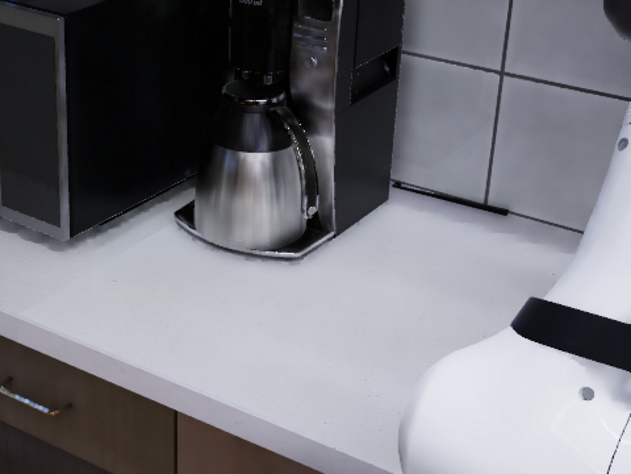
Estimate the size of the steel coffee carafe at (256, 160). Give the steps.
Real size ~ 18.8 cm
Endpoints: (256, 105), (256, 248)
Size in the image = 248 - 105 = 143 px
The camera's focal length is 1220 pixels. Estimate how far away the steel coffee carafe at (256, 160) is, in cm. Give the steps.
Depth = focal length * real size / size in the image = 1220 * 18.8 / 143 = 160.4 cm
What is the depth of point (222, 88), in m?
1.627
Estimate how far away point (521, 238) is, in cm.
166.7
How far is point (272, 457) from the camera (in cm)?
134.1
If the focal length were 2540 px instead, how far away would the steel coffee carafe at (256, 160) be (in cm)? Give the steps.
Depth = focal length * real size / size in the image = 2540 * 18.8 / 143 = 333.9 cm
